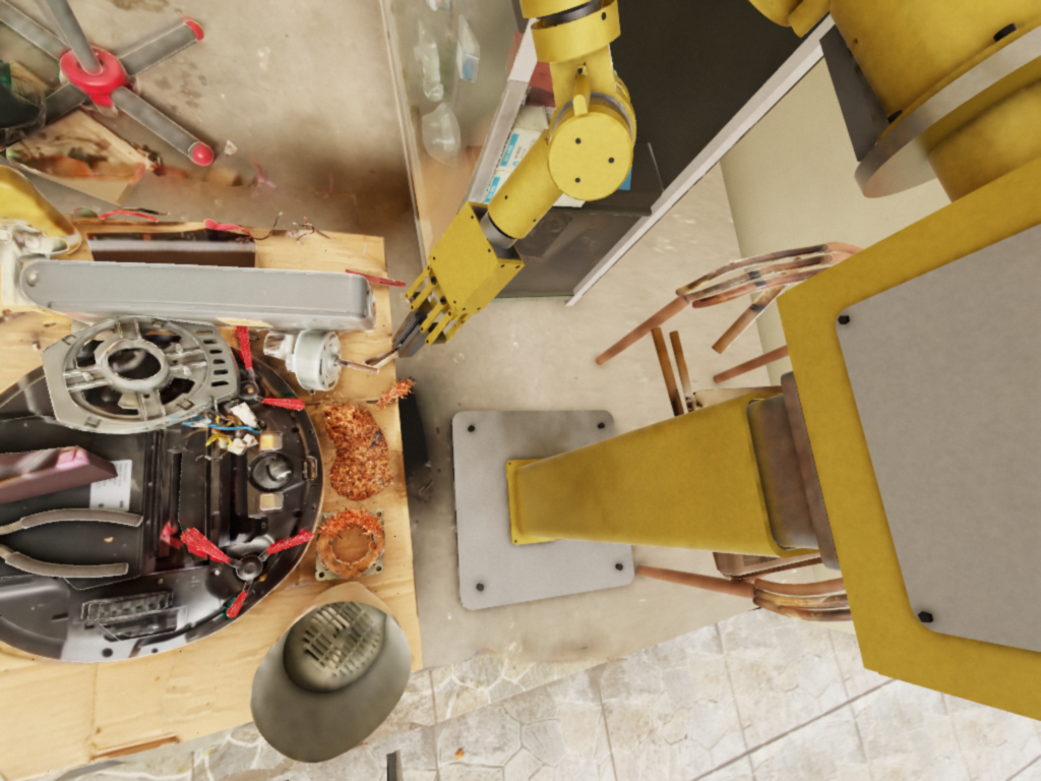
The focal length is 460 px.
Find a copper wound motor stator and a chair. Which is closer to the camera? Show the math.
Copper wound motor stator: at (362, 517), depth ≈ 55.9 cm
Chair: at (850, 248), depth ≈ 91.6 cm
Depths: 55.9 < 91.6
Answer: copper wound motor stator
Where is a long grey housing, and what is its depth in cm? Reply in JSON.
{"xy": [324, 302], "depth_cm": 50.9}
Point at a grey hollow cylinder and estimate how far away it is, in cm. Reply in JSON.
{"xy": [339, 689], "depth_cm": 52.1}
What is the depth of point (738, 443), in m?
0.462
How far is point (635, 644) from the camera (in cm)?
113.1
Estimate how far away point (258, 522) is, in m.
0.539
